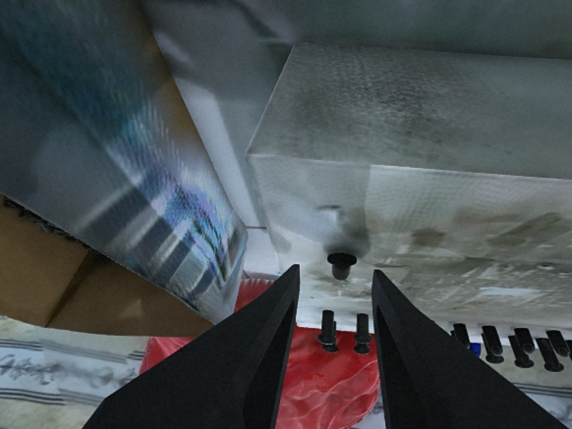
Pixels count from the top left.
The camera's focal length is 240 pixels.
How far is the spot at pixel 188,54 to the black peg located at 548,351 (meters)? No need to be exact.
0.36 m.
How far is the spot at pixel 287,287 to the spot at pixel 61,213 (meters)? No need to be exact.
0.10 m.
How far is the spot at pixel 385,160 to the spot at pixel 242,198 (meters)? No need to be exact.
0.21 m.
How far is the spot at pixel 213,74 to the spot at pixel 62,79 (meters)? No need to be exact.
0.08 m.
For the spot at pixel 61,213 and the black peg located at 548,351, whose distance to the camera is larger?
The black peg located at 548,351.
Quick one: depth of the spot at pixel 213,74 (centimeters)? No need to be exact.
16 cm.
